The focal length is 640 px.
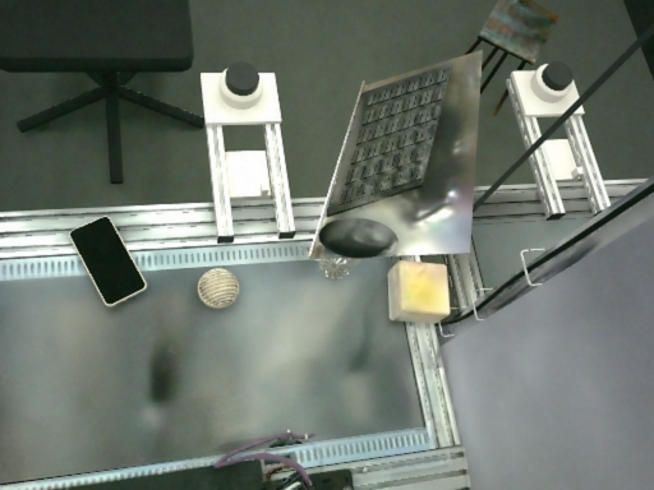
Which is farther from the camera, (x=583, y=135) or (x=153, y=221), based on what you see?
(x=583, y=135)

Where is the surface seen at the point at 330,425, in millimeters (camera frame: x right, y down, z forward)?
(6, 319, 1128)

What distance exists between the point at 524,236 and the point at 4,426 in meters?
1.04

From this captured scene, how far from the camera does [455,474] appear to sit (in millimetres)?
1153

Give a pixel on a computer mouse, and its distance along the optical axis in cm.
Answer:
(368, 239), 85.5 cm

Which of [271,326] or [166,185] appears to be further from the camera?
[166,185]

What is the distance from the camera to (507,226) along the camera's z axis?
1356mm

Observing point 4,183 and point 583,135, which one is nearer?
point 583,135

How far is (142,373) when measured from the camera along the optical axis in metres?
1.10

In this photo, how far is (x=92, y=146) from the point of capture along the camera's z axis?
205.9 cm

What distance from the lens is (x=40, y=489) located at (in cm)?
100.6

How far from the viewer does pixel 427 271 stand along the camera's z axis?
1203mm

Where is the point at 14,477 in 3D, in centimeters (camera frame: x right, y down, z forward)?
(-48.8, 36.4, 100.0)

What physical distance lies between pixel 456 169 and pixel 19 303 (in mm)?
764

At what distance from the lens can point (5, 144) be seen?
200.1 centimetres

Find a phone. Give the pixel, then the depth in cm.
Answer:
[106,272], 113.5 cm

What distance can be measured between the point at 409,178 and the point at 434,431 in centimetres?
52.2

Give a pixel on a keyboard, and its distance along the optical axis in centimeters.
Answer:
(387, 149), 92.0 centimeters

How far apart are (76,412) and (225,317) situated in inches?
11.49

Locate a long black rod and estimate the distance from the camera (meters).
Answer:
[645, 192], 0.681 meters

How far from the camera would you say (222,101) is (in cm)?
128.0
